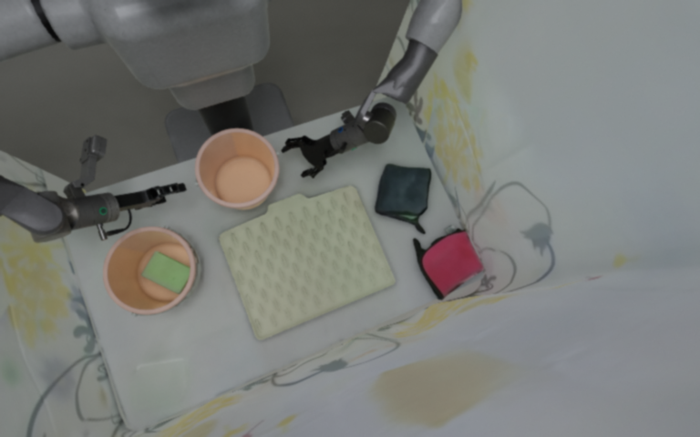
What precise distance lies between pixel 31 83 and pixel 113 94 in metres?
0.34

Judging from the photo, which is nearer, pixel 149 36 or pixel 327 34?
pixel 149 36

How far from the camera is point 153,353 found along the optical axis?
3.489 ft

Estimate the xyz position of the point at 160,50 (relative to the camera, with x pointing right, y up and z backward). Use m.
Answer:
(-0.301, 0.267, -0.681)

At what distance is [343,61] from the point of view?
2062mm

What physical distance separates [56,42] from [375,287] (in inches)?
33.64

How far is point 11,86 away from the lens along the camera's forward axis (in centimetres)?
183.7

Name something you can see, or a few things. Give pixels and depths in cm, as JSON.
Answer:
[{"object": "peach bucket", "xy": [224, 179], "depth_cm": 115.4}, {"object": "green sponge", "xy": [169, 271], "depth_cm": 107.1}, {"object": "pale green drying mat", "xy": [310, 257], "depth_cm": 114.9}]

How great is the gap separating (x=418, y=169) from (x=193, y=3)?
0.75m

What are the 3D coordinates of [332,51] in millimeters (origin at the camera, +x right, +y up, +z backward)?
(-86, 806, -2063)

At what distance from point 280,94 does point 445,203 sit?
0.88 metres

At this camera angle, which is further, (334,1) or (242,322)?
(334,1)

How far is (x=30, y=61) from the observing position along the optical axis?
186.5 cm

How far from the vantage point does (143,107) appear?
1.90m

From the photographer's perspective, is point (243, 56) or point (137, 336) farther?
point (137, 336)

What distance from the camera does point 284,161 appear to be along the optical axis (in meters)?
1.19

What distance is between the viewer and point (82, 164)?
0.82 metres

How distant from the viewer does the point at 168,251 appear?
1.10m
